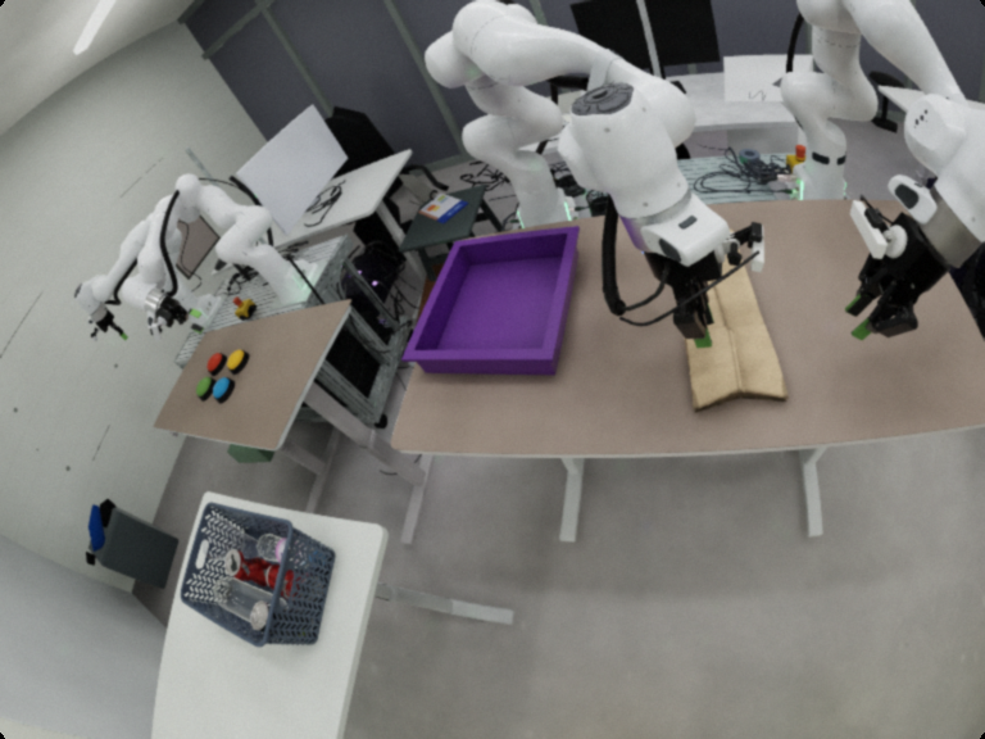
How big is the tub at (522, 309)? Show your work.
Real span ≈ 29.8 cm
Opposite edges: (428, 297), (570, 301)
Span in pixels = √((570 − 428)² + (301 − 297)²) = 142 px
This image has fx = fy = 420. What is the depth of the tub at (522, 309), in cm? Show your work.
Depth = focal length × real span ÷ span in pixels = 420 × 29.8 ÷ 142 = 88.1 cm
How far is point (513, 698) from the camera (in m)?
1.099
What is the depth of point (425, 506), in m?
1.657
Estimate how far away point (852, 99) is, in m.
0.553
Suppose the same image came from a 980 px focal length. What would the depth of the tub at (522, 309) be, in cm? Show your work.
Depth = focal length × real span ÷ span in pixels = 980 × 29.8 ÷ 142 = 205.7 cm
